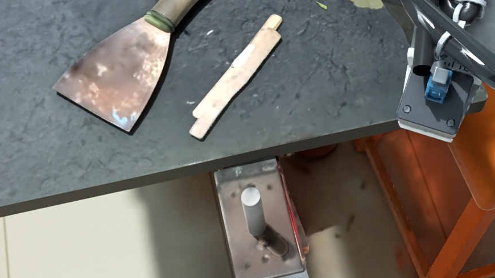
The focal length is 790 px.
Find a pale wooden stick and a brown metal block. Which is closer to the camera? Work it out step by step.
Pale wooden stick: pixel (217, 101), depth: about 62.4 cm
Brown metal block: pixel (258, 209), depth: about 54.7 cm
Comparison: 54.7 < 62.4
Closer: brown metal block
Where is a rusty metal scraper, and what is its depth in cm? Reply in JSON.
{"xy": [111, 76], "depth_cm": 63.2}
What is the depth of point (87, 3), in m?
0.678
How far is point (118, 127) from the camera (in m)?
0.619
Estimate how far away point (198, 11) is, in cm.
67.2
